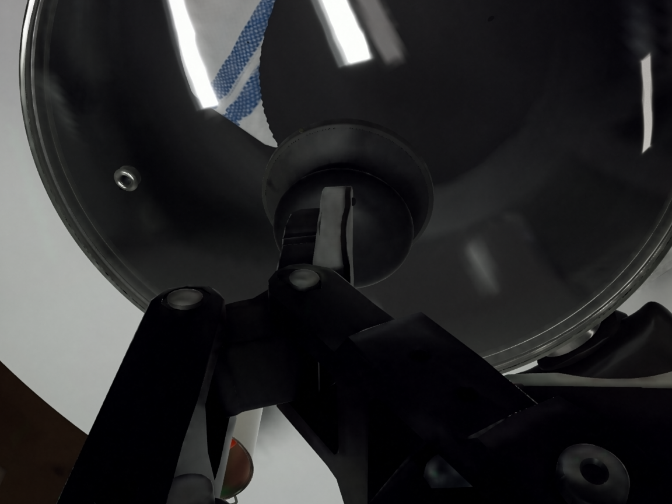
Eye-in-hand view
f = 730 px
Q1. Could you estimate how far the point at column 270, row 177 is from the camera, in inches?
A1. 9.7 in

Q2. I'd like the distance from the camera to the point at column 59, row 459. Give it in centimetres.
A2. 75.8 cm

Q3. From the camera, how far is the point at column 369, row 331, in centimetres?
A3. 9.7 cm

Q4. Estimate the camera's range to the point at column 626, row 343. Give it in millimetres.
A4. 313 mm

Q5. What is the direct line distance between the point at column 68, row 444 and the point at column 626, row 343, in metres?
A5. 0.638 m

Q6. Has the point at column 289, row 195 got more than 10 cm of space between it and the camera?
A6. yes

